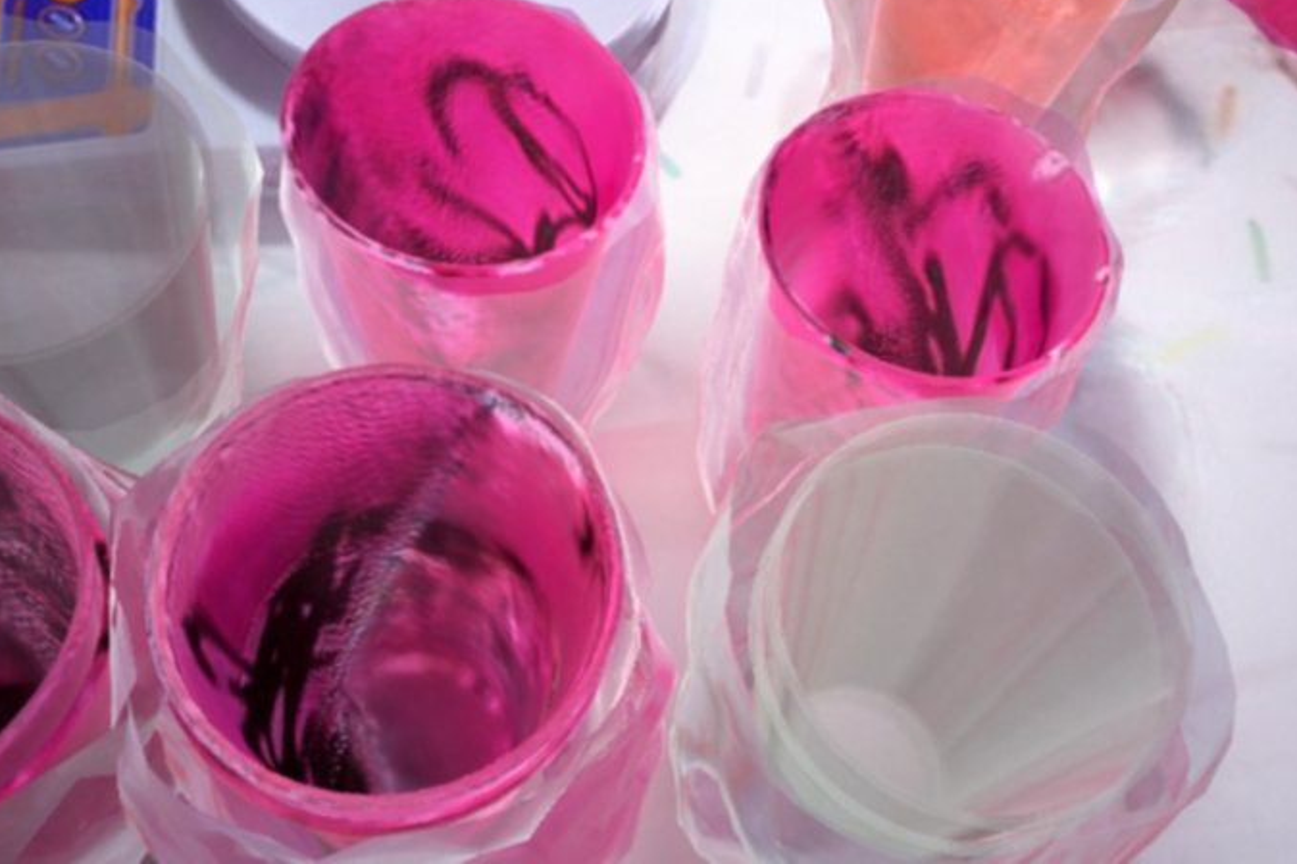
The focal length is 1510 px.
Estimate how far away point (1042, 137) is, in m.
0.330
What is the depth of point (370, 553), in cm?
30.6
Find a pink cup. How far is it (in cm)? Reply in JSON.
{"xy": [501, 176], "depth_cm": 37.0}
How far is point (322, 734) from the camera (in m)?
0.338
